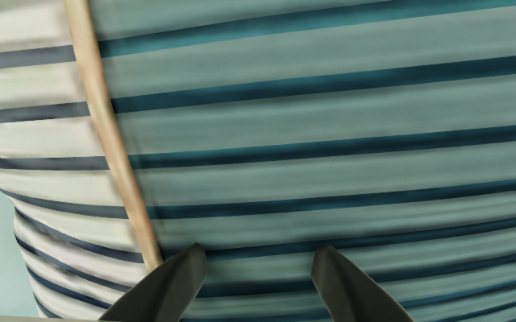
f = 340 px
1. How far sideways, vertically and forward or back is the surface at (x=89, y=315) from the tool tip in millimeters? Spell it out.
One hundred twelve millimetres left, sixty millimetres down, nineteen millimetres forward.
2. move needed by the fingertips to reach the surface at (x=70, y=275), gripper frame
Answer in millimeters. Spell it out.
One hundred twenty millimetres left, thirty millimetres down, eighteen millimetres forward.
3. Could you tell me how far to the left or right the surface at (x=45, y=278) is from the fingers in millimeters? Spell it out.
One hundred forty-eight millimetres left.
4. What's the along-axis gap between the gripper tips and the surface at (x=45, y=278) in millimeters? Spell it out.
Thirty-five millimetres.
